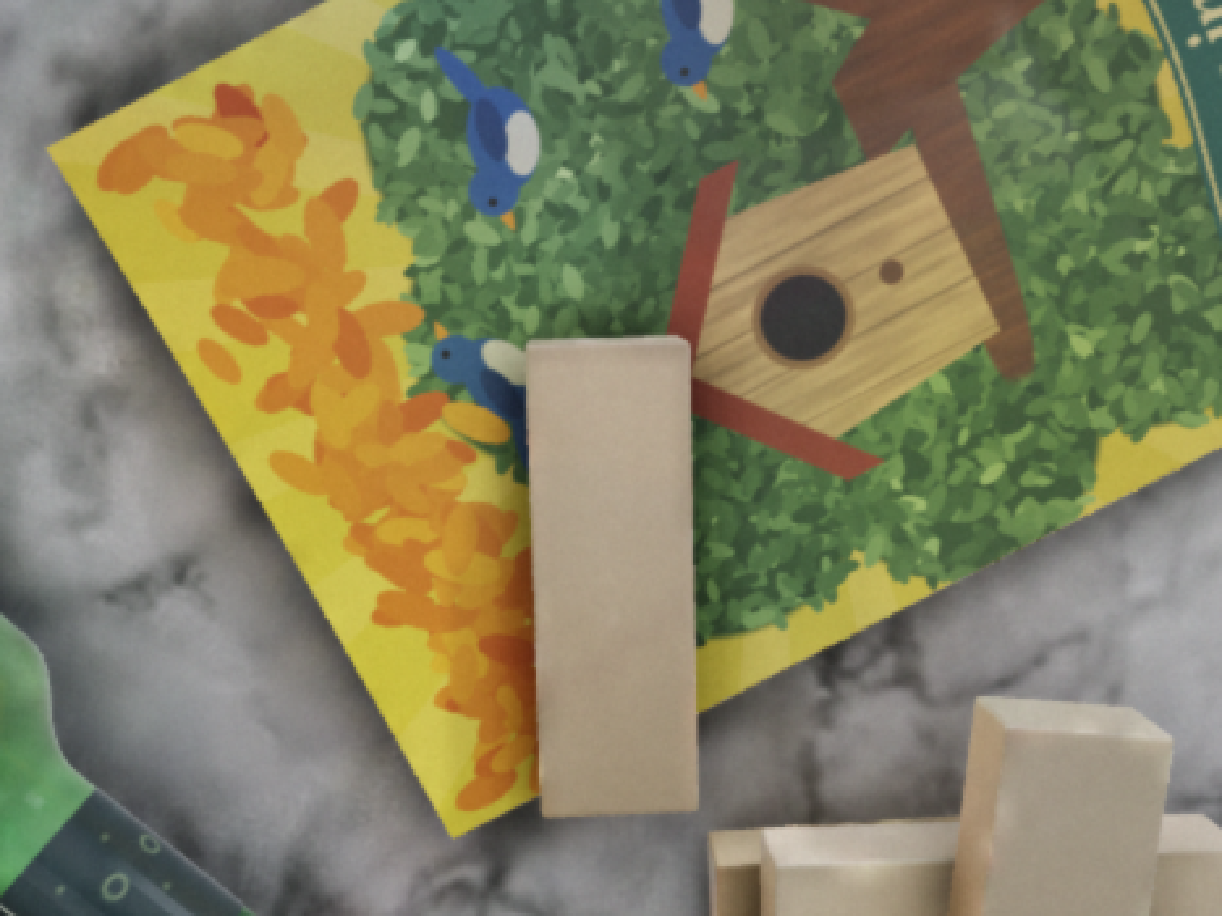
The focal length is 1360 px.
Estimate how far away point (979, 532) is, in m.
0.23
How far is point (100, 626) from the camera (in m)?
0.23
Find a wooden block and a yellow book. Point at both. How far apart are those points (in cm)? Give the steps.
Wooden block: at (637, 692), depth ~ 21.3 cm
Yellow book: at (851, 116), depth ~ 21.8 cm
Gap across the image ~ 9.8 cm
Depth gap = 21.8 - 21.3 = 0.5 cm
Distance = sqrt(gap across the image**2 + depth gap**2) = sqrt(9.8**2 + 0.5**2) = 9.8 cm
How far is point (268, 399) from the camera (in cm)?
22.0
